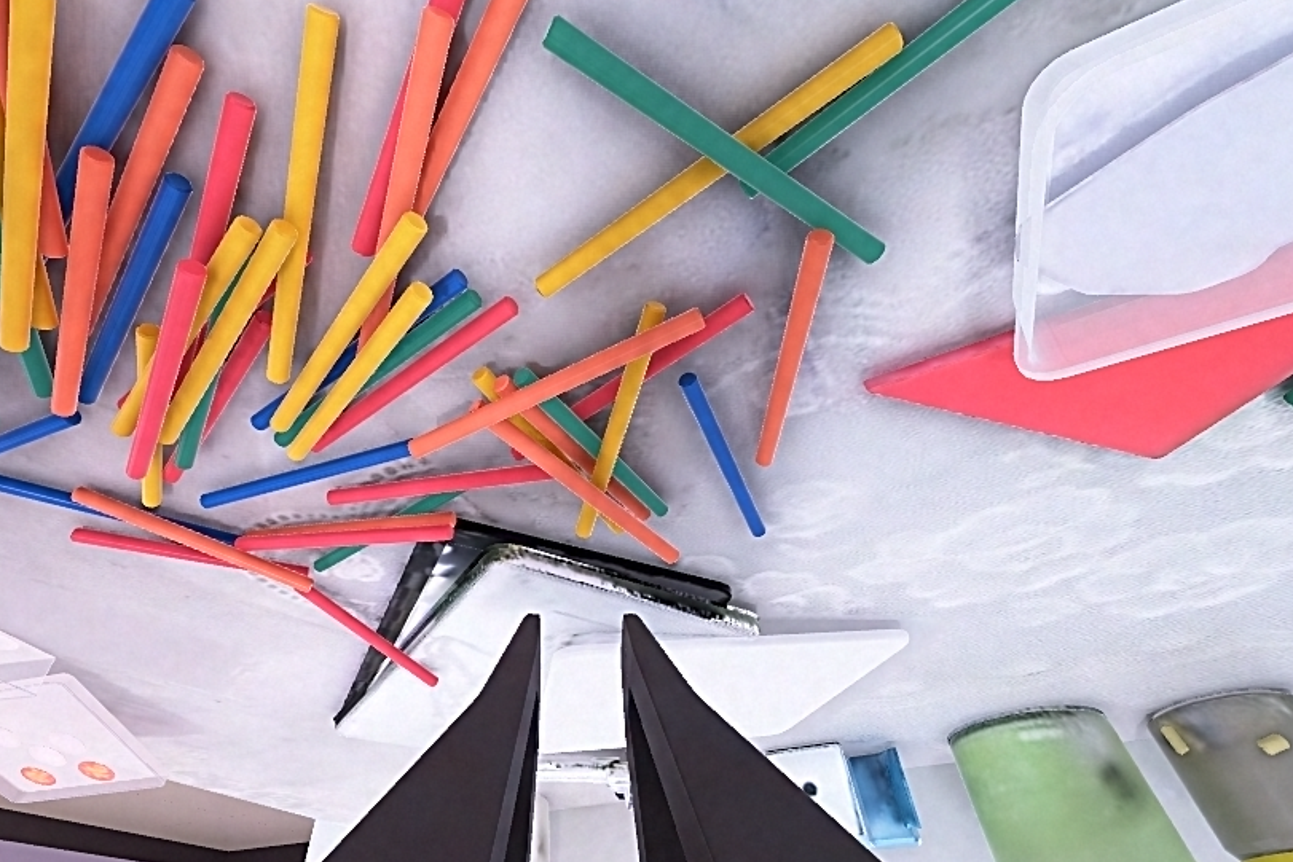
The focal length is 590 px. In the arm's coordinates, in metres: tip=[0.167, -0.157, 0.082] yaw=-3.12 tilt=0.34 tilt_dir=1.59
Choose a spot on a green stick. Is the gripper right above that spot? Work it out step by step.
Green stick: pixel (877, 90)
Going straight down, the gripper lands at: (577, 492)
Gap right in the image ≈ 0.049 m
Gap up in the image ≈ 0.091 m
Image right, in the arm's axes = (cos(yaw), sin(yaw)) = (cos(-3.12), sin(-3.12)) = (-1.000, -0.022)
Image up, in the arm's axes = (-sin(yaw), cos(yaw)) = (0.022, -1.000)
Move = gap right × image right + gap up × image up = 0.049 × (-1.000, -0.022) + 0.091 × (0.022, -1.000) = (-0.047, -0.092) m
New position = tip + move = (0.167, -0.157) + (-0.047, -0.092) = (0.120, -0.249) m
Length of the move = √((-0.047)² + (-0.092)²) = 0.103 m
Lined up (within 0.02 m)? 0.103 ≥ 0.02, so no
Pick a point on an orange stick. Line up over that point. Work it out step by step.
Orange stick: pixel (815, 263)
Going straight down, the gripper lands at: (577, 492)
Gap right in the image ≈ 0.044 m
Gap up in the image ≈ 0.064 m
Image right, in the arm's axes = (cos(yaw), sin(yaw)) = (cos(-3.12), sin(-3.12)) = (-1.000, -0.022)
Image up, in the arm's axes = (-sin(yaw), cos(yaw)) = (0.022, -1.000)
Move = gap right × image right + gap up × image up = 0.044 × (-1.000, -0.022) + 0.064 × (0.022, -1.000) = (-0.043, -0.065) m
New position = tip + move = (0.167, -0.157) + (-0.043, -0.065) = (0.124, -0.222) m
Length of the move = √((-0.043)² + (-0.065)²) = 0.078 m
Already lined up (within 0.02 m)? 0.078 ≥ 0.02, so no
